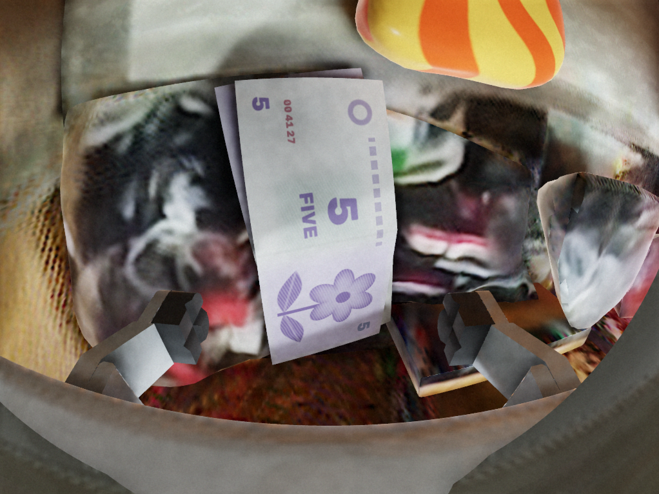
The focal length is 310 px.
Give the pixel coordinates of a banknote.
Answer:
(344, 155)

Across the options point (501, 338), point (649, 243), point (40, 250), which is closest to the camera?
point (501, 338)

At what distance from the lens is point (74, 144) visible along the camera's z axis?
94mm

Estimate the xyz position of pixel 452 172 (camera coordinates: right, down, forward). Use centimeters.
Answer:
(6.1, -3.7, 14.2)

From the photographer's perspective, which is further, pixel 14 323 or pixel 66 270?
pixel 66 270

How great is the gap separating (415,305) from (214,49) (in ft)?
0.565

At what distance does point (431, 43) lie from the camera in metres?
0.095

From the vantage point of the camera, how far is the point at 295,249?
12.0 centimetres

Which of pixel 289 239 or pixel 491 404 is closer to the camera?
pixel 289 239

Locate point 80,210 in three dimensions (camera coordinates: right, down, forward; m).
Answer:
(-0.105, -0.016, 0.101)

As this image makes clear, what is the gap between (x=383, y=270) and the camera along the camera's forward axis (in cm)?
14.6

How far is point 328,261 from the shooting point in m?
0.130

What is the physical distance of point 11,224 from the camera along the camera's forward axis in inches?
3.15

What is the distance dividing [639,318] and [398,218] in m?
0.144

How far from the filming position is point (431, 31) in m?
0.092

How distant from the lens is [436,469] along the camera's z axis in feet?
0.120

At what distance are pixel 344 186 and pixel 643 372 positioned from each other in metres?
0.116

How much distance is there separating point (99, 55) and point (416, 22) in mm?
145
